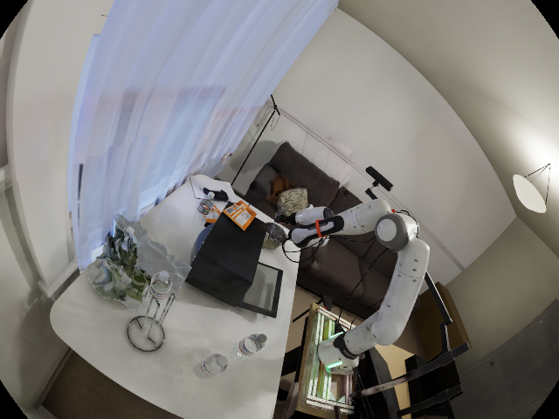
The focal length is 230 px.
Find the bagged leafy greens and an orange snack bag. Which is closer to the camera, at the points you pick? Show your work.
Bagged leafy greens: at (121, 262), depth ~ 61.5 cm
Orange snack bag: at (239, 216), depth ~ 89.5 cm
Comparison: 61.5 < 89.5
Closer to the camera: bagged leafy greens
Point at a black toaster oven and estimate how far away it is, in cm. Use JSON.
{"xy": [226, 262], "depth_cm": 71.2}
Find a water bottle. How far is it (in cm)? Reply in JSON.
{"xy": [205, 365], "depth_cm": 47.2}
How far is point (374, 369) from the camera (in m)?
0.745
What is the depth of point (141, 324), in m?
0.557
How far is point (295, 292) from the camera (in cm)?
214.9
